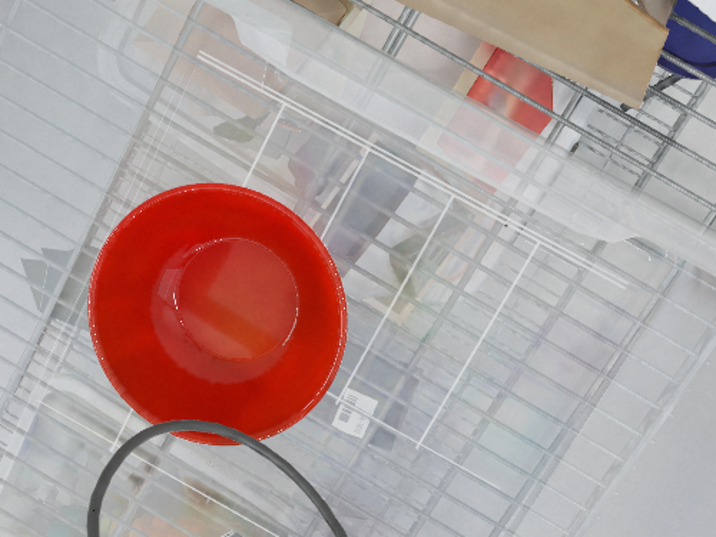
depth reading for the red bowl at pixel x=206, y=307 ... 71 cm
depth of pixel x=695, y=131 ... 136 cm
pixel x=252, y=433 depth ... 67 cm
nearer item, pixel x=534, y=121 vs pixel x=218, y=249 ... pixel x=218, y=249
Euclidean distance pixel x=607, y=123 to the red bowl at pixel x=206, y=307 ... 79 cm
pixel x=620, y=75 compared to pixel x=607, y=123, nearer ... pixel x=620, y=75
